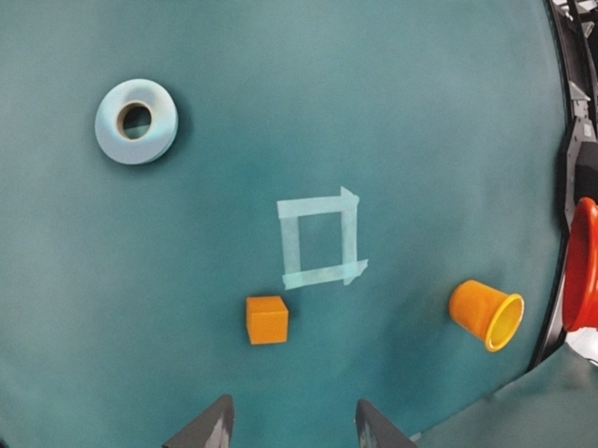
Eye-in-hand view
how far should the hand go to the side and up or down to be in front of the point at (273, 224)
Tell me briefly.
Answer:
Just 0.016 meters to the left and 0.048 meters up.
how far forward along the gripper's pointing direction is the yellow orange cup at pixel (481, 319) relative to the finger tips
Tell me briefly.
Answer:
Something like 0.125 meters.
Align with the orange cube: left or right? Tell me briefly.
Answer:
Left.
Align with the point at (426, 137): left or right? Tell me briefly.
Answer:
Right, I think.
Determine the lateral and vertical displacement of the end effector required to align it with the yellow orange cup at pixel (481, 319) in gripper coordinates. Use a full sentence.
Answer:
Move the gripper 0.169 meters to the right and 0.043 meters down.
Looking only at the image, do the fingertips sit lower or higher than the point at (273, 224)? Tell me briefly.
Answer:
The fingertips are lower in the image.
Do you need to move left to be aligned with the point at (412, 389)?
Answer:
no
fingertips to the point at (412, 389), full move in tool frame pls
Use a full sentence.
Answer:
The gripper should go 0.135 meters to the right, 0.161 meters down and 0.167 meters forward.
